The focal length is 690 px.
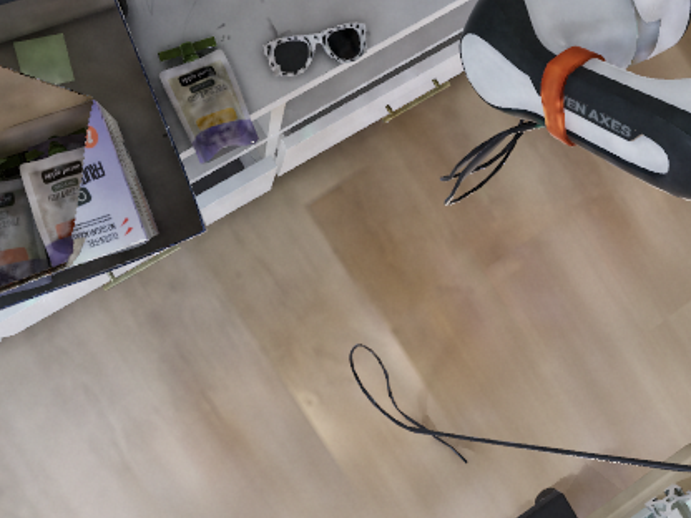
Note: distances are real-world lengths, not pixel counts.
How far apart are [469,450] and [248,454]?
1.447 feet

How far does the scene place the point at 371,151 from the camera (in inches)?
54.99

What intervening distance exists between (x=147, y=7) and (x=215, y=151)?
7.30 inches

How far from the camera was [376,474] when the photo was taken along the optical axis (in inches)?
54.23

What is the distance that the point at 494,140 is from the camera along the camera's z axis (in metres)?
0.58

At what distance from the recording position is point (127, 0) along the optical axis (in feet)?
2.50

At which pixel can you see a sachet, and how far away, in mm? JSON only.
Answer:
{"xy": [221, 102], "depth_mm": 753}

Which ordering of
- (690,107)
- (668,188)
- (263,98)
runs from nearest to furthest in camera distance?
(690,107) < (668,188) < (263,98)

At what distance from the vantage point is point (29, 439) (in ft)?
4.22

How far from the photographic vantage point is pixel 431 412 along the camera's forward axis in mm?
1397

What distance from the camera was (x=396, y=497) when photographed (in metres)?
1.38

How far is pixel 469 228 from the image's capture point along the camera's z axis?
142.1cm

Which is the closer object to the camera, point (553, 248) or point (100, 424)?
point (100, 424)

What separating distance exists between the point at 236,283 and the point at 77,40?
26.84 inches

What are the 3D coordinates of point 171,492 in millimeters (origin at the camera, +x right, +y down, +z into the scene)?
(-330, 442, 1321)

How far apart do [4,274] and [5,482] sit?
2.510 ft

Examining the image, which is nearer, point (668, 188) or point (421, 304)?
point (668, 188)

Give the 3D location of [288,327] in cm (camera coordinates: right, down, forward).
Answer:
(-11.3, 13.5, 136.2)
